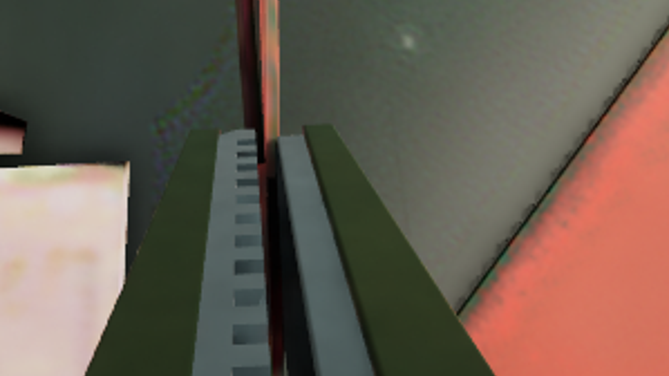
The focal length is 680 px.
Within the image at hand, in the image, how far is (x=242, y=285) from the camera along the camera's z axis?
43 mm

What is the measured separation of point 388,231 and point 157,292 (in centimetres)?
1.8

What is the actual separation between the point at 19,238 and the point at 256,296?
157mm

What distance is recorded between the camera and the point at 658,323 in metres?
0.202

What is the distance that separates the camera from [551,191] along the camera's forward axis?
0.656 ft

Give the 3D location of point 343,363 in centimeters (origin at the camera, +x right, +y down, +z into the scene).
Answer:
(0.0, 0.9, 3.6)

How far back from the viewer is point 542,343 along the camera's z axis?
0.198m

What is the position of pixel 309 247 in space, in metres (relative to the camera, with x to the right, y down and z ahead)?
(-0.002, 0.004, 0.049)

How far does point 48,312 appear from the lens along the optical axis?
17.8 cm

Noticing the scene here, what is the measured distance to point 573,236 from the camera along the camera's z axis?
200mm

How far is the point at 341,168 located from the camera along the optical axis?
0.063 m

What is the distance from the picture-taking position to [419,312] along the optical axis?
4.0 centimetres

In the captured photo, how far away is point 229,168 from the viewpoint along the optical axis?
6.3cm

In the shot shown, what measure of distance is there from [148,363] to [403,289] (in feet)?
0.053

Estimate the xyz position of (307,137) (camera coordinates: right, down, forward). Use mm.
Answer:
(-3, -5, 73)
